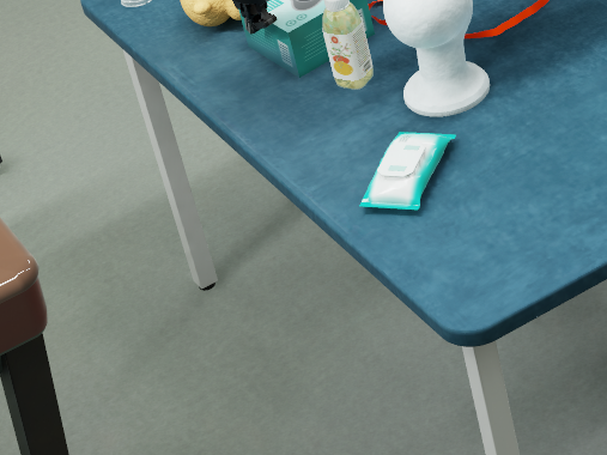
From the camera, how far is the spot at pixel (55, 95)?
Answer: Its depth is about 5.48 meters.
Estimate depth: the orange lanyard seen at (487, 32).
Answer: Looks like 3.96 meters.
How distant is the drink bottle seen at (341, 32) from the orange lanyard seen at (487, 32)?
Answer: Approximately 0.28 meters.
Give me the range from the camera to the drink bottle seen at (341, 32).
Answer: About 3.84 meters.
Please tell me the depth of the spot at pixel (145, 335) as seen from the camera.
Answer: It's 4.68 meters away.
At what distance from the camera does the spot at pixel (140, 6) appear?
Answer: Approximately 4.29 meters.
